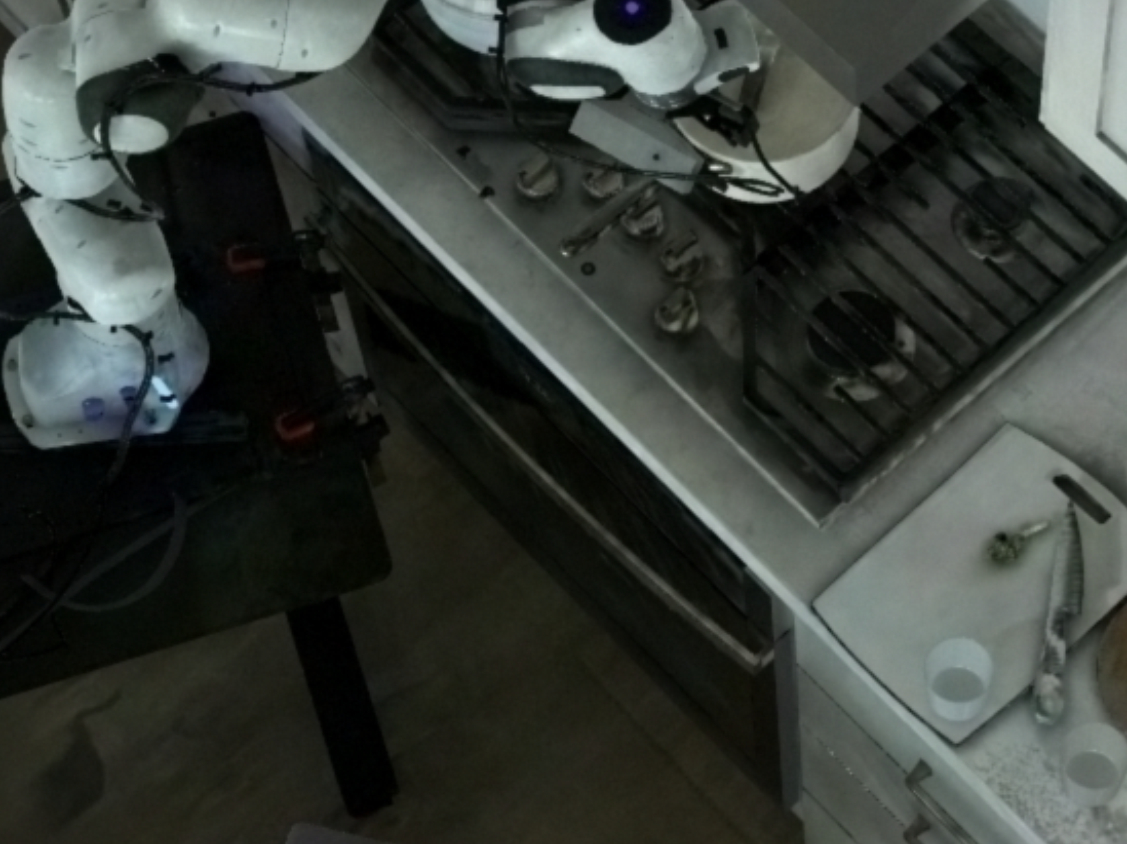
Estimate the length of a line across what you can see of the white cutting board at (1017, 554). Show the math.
Actual size: about 31.2 cm
Edges: (878, 683), (1099, 480)
Apparent size = sqrt((1099 - 878)^2 + (683 - 480)^2) = 300 px
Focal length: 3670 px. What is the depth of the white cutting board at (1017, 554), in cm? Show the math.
Depth = focal length * actual size / apparent size = 3670 * 31.2 / 300 = 381.7 cm
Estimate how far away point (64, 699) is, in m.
4.64
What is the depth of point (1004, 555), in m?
3.66
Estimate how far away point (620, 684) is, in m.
4.63
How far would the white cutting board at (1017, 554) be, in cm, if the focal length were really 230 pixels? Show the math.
Depth = focal length * actual size / apparent size = 230 * 31.2 / 300 = 23.9 cm
